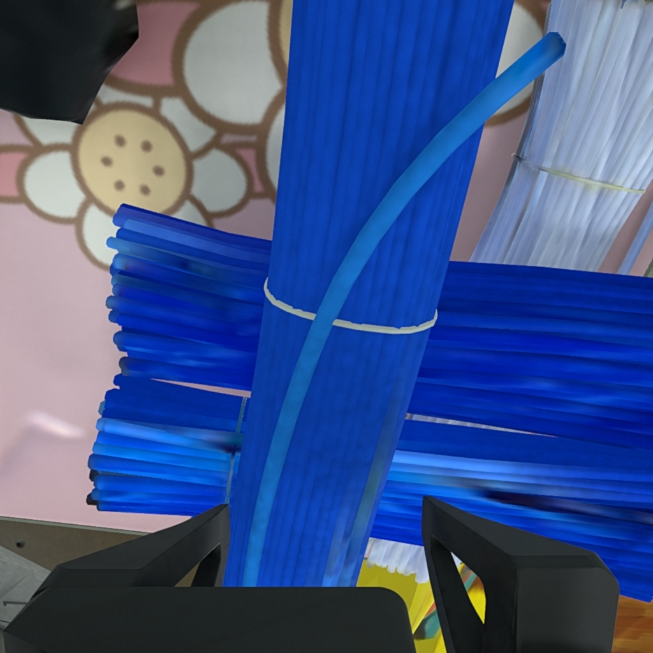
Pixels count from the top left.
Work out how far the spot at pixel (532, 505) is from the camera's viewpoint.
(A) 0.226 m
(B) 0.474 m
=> A
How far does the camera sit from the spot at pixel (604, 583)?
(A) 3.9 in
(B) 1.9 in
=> A
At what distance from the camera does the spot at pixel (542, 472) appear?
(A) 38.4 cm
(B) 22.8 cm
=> B
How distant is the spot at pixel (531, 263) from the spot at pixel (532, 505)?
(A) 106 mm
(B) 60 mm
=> A
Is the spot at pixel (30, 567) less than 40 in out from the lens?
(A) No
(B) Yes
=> B
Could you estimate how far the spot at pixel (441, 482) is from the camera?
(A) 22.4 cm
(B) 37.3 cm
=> A
